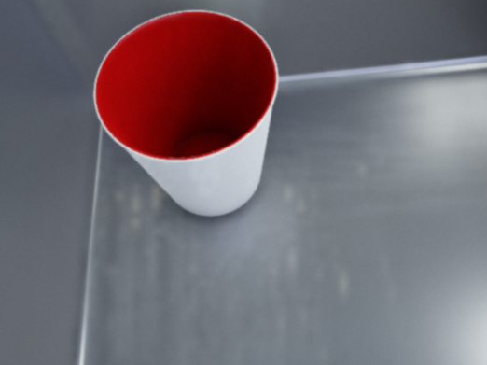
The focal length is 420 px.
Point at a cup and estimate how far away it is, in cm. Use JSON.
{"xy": [167, 68], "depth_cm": 25.5}
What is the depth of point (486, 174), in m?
0.29
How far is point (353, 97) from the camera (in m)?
0.33
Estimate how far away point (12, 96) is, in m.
0.21
